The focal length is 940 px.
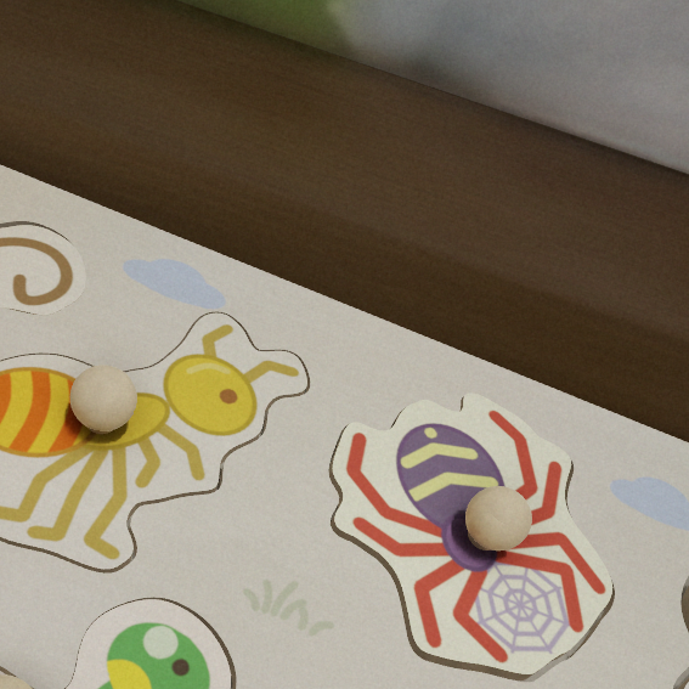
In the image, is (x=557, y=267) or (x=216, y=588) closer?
(x=216, y=588)

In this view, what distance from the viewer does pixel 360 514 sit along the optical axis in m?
0.184

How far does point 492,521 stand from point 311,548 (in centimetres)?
3.5

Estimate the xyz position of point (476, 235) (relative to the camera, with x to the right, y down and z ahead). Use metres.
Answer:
(0.035, -0.029, 0.262)

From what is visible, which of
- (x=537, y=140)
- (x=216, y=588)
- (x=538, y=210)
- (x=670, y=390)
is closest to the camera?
(x=216, y=588)

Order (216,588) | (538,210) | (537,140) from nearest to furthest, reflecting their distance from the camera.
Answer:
1. (216,588)
2. (538,210)
3. (537,140)

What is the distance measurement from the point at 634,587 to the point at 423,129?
5.92 inches

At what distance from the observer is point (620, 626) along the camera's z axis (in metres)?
0.185

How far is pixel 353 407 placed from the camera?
20.1 cm

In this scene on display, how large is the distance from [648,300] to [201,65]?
5.54 inches

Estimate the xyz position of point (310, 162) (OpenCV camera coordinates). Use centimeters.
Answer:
(-1.0, -4.9, 26.2)

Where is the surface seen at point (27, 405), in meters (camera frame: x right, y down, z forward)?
(-0.062, 0.012, 0.178)

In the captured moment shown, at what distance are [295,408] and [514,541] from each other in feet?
0.170

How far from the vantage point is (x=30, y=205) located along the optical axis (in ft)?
0.696

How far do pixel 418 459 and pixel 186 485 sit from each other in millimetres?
50

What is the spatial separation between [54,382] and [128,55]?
123 mm

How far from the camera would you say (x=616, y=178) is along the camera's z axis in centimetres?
29.8

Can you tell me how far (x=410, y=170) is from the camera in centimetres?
27.2

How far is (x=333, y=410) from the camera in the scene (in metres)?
0.199

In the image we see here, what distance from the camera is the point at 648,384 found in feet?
0.796

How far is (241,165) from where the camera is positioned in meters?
0.253

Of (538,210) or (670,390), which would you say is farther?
(538,210)

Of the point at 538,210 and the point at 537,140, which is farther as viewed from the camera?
the point at 537,140
